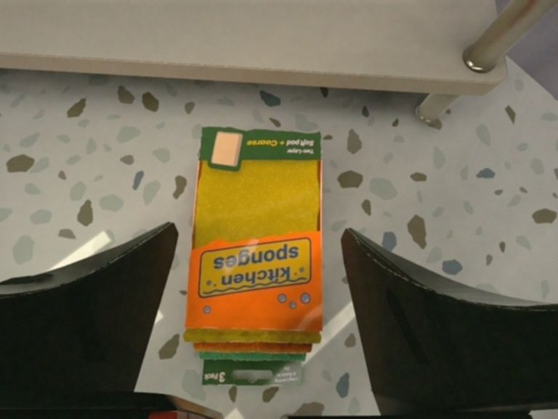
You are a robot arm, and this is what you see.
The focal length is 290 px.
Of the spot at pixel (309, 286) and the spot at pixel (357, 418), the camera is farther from the spot at pixel (309, 286).
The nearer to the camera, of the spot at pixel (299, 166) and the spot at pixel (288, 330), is the spot at pixel (288, 330).
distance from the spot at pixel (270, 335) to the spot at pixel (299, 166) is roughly 9.2 cm
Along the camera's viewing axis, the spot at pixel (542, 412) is 20.1 cm out.
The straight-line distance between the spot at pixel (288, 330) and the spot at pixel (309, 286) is 2.4 cm.
